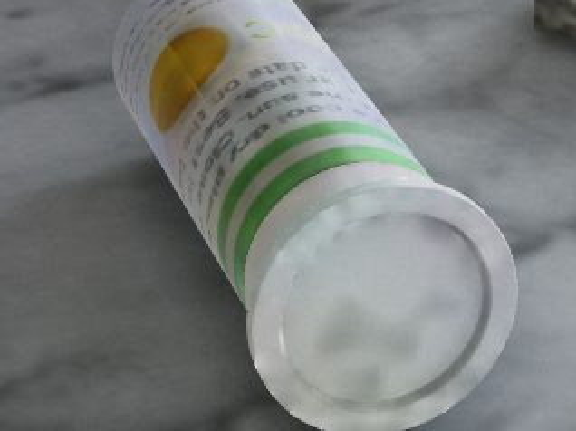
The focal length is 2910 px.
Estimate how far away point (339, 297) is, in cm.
34.4
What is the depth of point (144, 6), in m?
0.407
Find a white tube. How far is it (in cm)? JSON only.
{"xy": [211, 129], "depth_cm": 37.2}
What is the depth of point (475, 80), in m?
0.443
